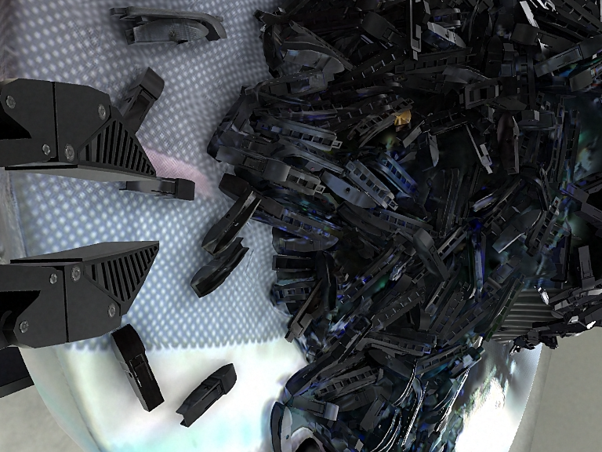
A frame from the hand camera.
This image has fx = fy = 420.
the spot at pixel (130,133)/the black plastic component at (244,116) farther from lens:
The black plastic component at (244,116)
the dark grey plastic component at (187,30) vs the spot at pixel (372,439) farther:
The spot at pixel (372,439)
Euclidean distance the dark grey plastic component at (187,30) to the black plastic component at (244,116):
7 cm
Euclidean the spot at pixel (130,133)–the spot at pixel (480,92):
26 cm
viewer distance to the spot at pixel (224,174):
31 cm
camera range to the spot at pixel (556,156):
38 cm
the spot at pixel (547,326) depth estimate:
57 cm
